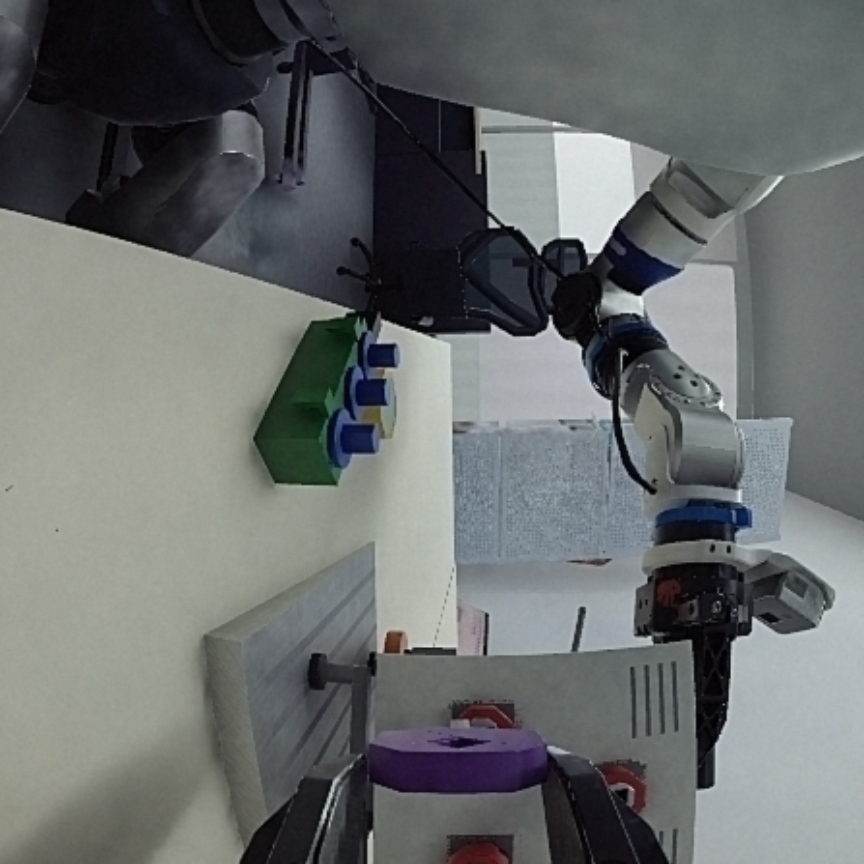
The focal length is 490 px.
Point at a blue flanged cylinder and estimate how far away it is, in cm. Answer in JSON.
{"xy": [346, 432], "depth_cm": 17.8}
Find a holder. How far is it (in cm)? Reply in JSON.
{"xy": [304, 460], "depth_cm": 17.4}
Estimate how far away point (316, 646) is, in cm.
18.9
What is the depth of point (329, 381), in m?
0.189
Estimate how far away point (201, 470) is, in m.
0.136
